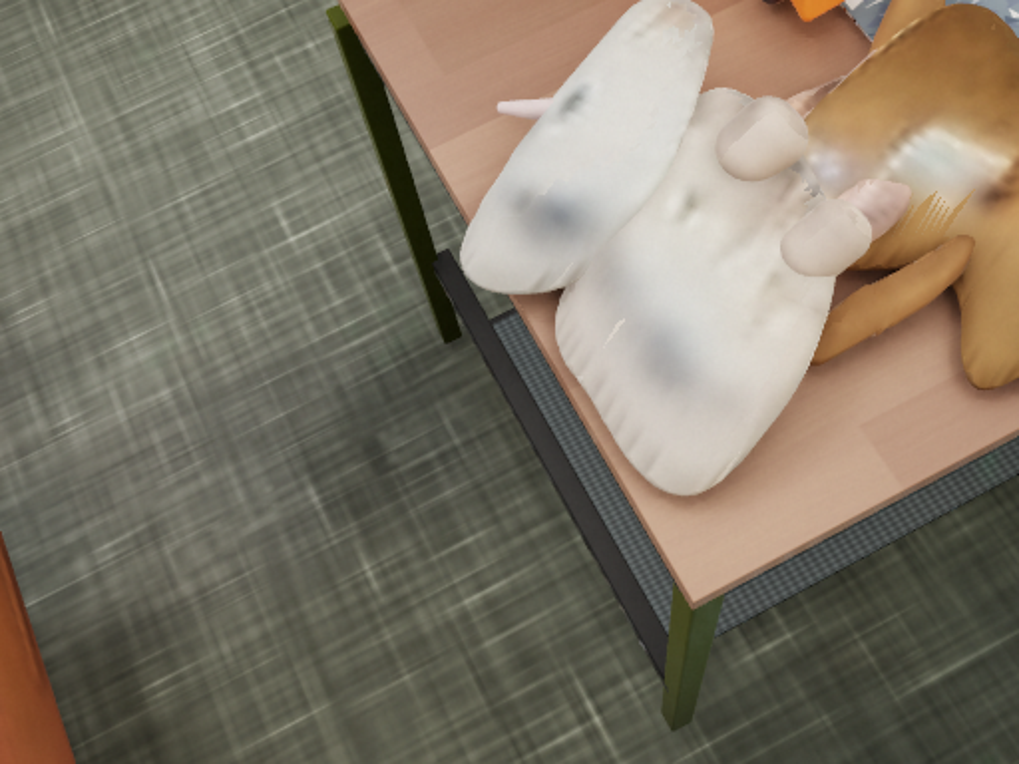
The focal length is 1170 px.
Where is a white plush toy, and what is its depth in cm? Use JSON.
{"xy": [647, 263], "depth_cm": 59.2}
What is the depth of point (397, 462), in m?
1.12
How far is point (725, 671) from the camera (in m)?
1.01
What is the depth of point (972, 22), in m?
0.63
